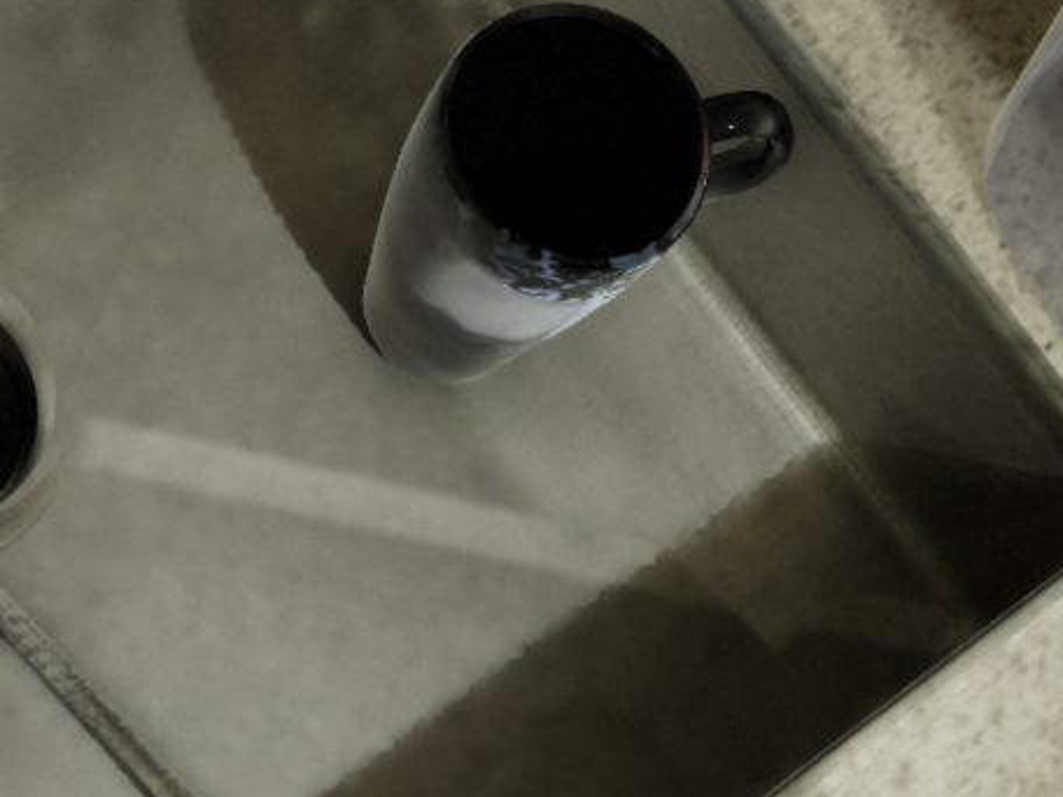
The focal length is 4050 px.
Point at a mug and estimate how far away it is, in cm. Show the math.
Location: (560, 133)
Opposite edges: (453, 56), (625, 286)
Span in the image = sqrt((625 - 453)^2 + (286 - 56)^2) = 287 px
True span: about 8.9 cm
Distance = focal length * true span / span in the image = 4050 * 8.9 / 287 = 125.6 cm
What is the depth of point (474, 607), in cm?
136.8
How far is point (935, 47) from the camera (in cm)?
130.7
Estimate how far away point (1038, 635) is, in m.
1.253
